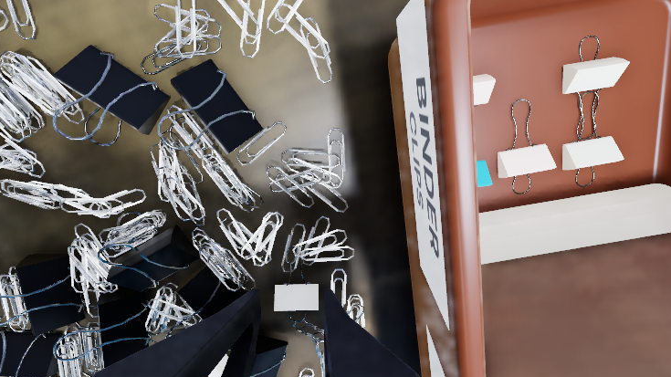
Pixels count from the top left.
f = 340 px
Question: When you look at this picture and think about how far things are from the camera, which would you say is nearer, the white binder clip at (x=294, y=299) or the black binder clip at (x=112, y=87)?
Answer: The black binder clip.

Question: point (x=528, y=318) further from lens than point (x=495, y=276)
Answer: No.

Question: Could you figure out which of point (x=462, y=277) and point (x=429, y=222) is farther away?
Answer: Point (x=429, y=222).

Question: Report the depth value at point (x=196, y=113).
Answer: 12.2 cm.

